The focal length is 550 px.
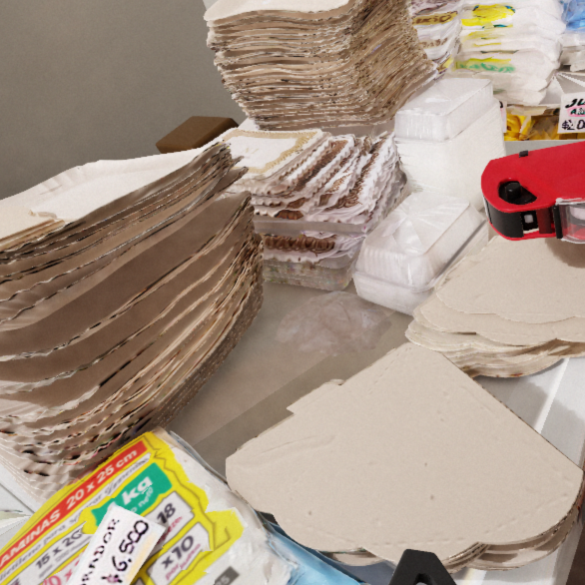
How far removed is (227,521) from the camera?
0.455 metres

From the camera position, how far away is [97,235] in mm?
495

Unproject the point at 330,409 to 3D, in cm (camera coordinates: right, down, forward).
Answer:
(3.7, 10.9, 51.7)

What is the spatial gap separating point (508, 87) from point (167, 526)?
1235 mm

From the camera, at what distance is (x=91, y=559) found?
431 mm

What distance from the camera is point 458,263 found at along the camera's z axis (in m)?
0.704

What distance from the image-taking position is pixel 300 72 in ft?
2.662

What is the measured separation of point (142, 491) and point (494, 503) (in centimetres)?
30.5

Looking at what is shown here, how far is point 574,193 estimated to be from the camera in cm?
51.9

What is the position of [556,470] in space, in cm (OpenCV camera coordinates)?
(19.3, 13.0, 39.8)

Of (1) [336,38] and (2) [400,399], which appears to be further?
(1) [336,38]

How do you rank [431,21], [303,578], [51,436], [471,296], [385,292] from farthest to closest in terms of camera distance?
1. [431,21]
2. [385,292]
3. [471,296]
4. [51,436]
5. [303,578]

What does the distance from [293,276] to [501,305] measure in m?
0.336

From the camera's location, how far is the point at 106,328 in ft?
1.963

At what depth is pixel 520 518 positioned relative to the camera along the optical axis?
14.99 inches

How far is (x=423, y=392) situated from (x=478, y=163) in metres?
0.459

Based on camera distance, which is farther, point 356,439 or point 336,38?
point 336,38
